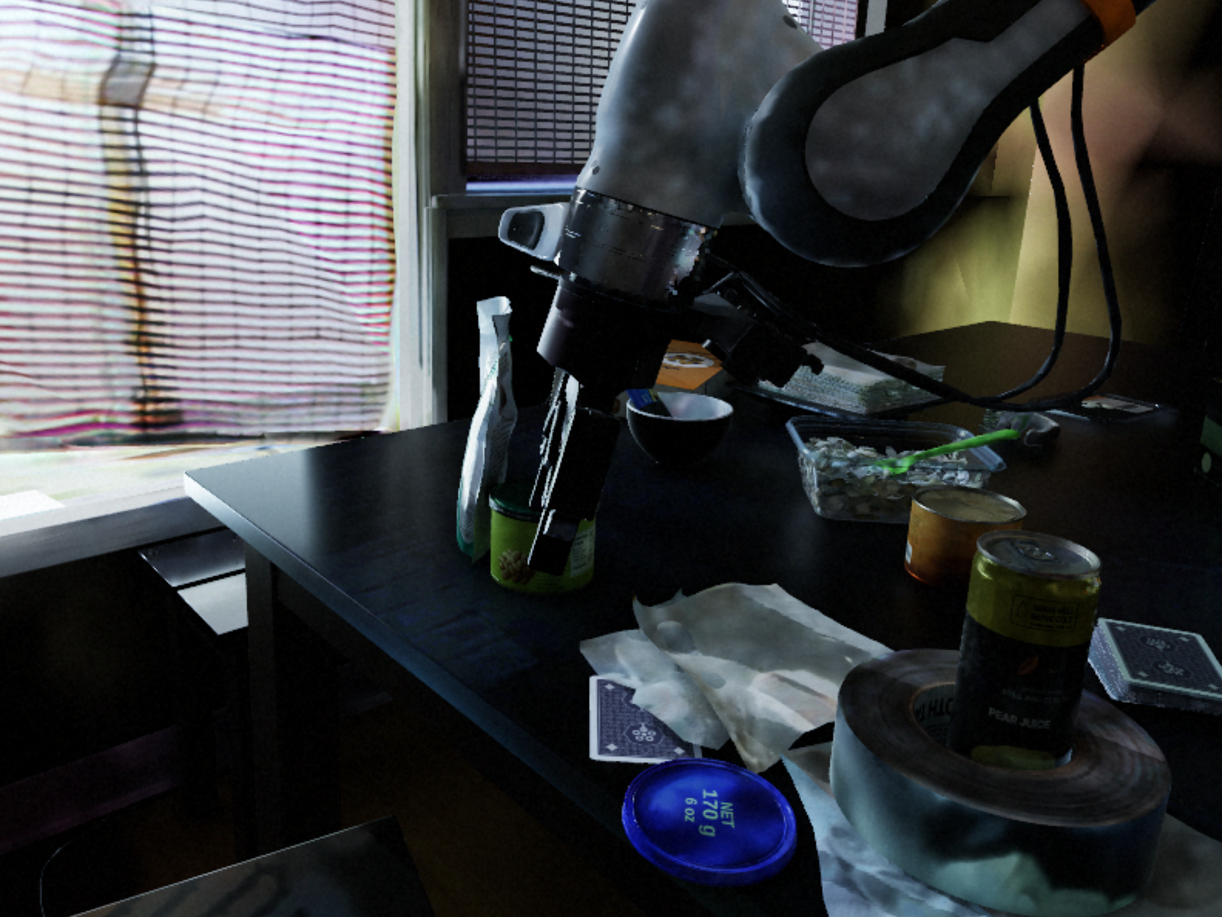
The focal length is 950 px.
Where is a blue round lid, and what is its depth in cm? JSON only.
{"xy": [670, 811], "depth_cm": 47.9}
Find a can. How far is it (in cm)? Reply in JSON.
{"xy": [1039, 619], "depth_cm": 43.9}
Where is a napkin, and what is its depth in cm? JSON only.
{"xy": [656, 692], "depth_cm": 57.0}
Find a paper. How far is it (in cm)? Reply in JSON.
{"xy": [793, 692], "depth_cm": 57.8}
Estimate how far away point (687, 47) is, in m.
0.494
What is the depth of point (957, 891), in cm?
43.2
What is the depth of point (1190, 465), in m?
1.093
